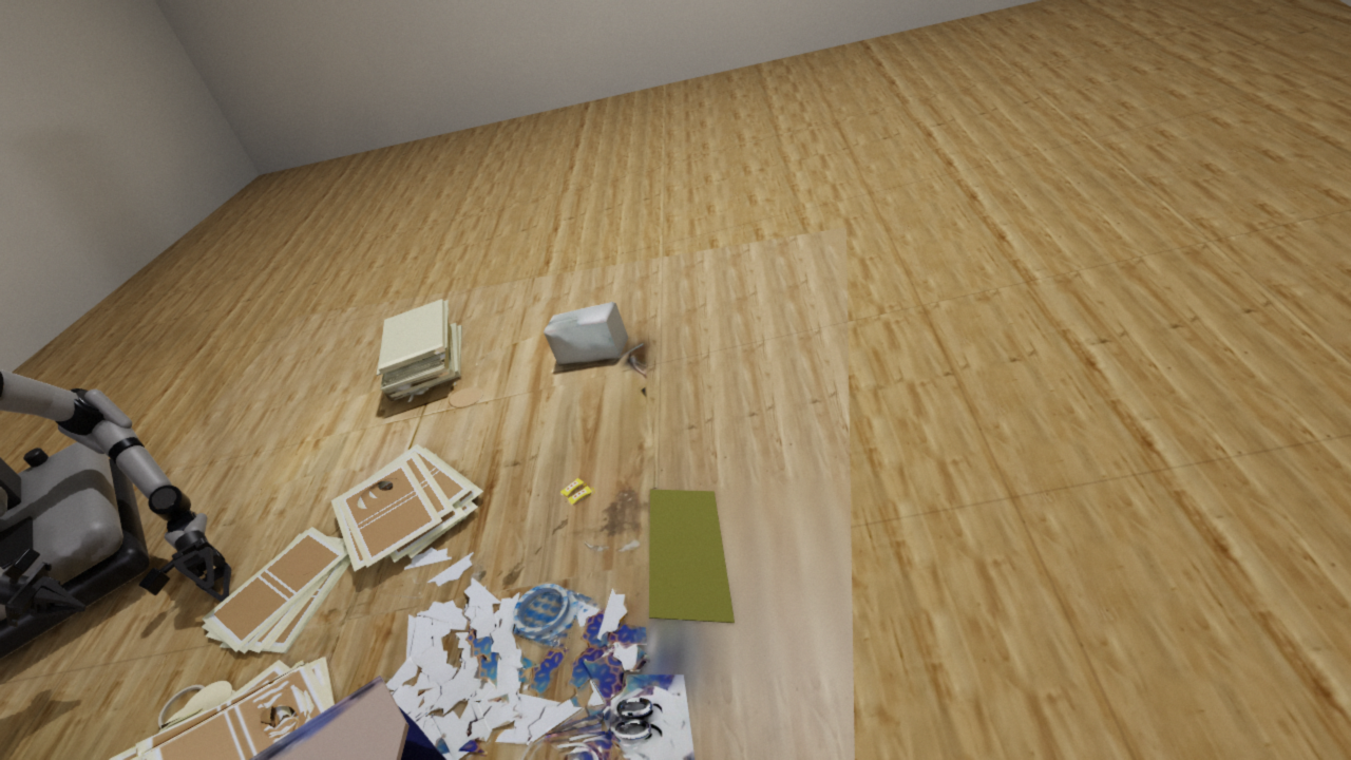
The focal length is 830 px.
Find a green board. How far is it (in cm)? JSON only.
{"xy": [699, 592], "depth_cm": 137.1}
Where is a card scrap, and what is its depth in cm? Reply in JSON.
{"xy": [429, 633], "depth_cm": 145.7}
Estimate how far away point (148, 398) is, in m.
2.522
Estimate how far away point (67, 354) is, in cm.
299.5
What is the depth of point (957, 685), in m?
1.131
